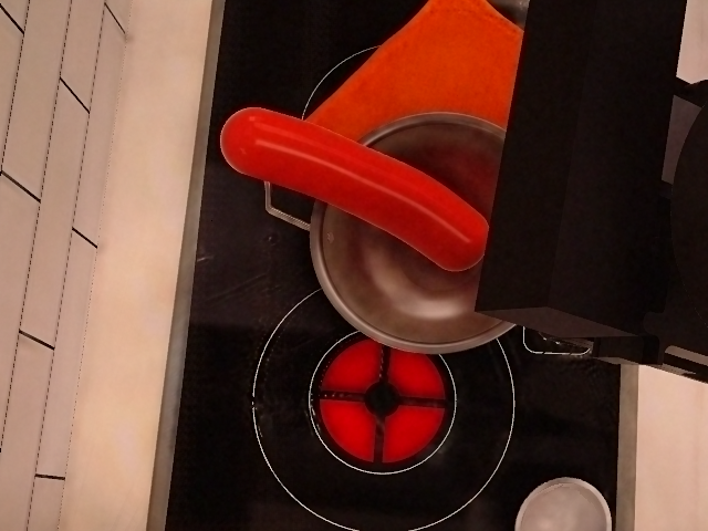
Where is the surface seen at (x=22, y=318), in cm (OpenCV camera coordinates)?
(-11.9, 1.9, 35.7)

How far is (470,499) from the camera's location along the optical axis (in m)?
0.40

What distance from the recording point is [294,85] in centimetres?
44.3

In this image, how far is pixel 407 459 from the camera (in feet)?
1.33

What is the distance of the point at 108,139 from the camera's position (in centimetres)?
44.1

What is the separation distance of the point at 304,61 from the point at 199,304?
119 mm

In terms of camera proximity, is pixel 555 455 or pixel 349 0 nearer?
pixel 555 455

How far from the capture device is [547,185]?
210 mm

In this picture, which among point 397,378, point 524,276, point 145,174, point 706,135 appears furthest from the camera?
point 145,174

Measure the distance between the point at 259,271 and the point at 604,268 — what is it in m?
0.24

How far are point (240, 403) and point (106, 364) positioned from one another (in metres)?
0.06

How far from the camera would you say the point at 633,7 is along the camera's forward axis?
0.22 meters

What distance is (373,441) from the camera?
40.8cm

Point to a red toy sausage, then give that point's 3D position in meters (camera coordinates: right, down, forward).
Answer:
[260,136], at (-0.034, -0.047, 0.366)

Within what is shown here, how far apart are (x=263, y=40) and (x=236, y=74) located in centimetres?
2.0

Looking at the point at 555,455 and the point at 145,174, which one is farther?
the point at 145,174

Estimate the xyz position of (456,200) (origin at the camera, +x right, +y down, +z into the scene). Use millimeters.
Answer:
(40, -25, 391)

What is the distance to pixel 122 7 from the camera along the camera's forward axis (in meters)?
0.45
